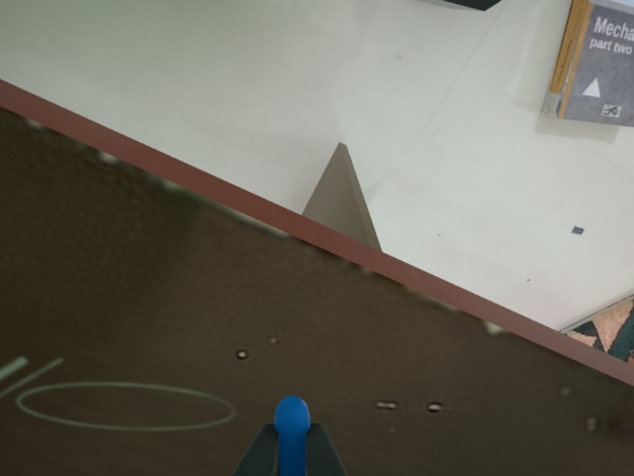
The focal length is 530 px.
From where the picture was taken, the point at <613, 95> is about 113.4 cm away.
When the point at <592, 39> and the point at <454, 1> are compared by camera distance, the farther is the point at <592, 39>.
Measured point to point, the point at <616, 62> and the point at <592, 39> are 7.4 cm apart.
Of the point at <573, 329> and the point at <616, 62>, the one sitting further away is the point at <573, 329>.
